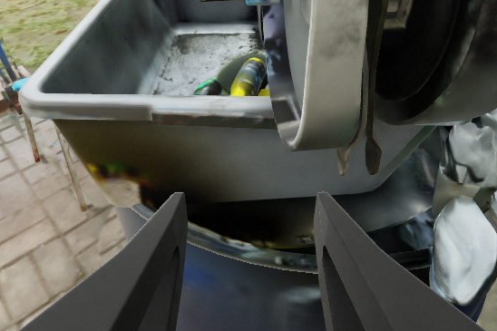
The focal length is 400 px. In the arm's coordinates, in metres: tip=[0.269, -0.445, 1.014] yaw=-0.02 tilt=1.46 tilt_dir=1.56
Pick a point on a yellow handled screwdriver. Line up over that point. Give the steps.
Yellow handled screwdriver: at (252, 78)
Going straight down, the gripper lands: below the picture
Gap right in the picture ≈ -0.004 m
Gap up in the picture ≈ 0.283 m
Picture right, in the arm's axes = (cos(yaw), sin(yaw)) = (cos(-0.02), sin(-0.02)) = (1.000, -0.020)
Picture up, in the arm's axes = (-sin(yaw), cos(yaw)) = (0.020, 1.000)
Move = gap right × picture right + gap up × picture up = -0.004 × (1.000, -0.020) + 0.283 × (0.020, 1.000) = (0.002, 0.283) m
New position = tip + move = (0.269, -0.445) + (0.002, 0.283) = (0.271, -0.162) m
Distance to move = √(0.002² + 0.283²) = 0.283 m
Lined up before the move (within 0.02 m)? 0.283 ≥ 0.02, so no
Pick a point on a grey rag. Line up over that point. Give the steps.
Grey rag: at (478, 155)
Going straight down, the gripper lands: below the picture
Gap right in the picture ≈ 0.162 m
Gap up in the picture ≈ 0.132 m
Picture right, in the arm's axes = (cos(yaw), sin(yaw)) = (cos(-0.02), sin(-0.02)) = (1.000, -0.020)
Picture up, in the arm's axes = (-sin(yaw), cos(yaw)) = (0.020, 1.000)
Move = gap right × picture right + gap up × picture up = 0.162 × (1.000, -0.020) + 0.132 × (0.020, 1.000) = (0.165, 0.129) m
New position = tip + move = (0.269, -0.445) + (0.165, 0.129) = (0.434, -0.316) m
Distance to move = √(0.165² + 0.129²) = 0.209 m
Lined up before the move (within 0.02 m)? 0.209 ≥ 0.02, so no
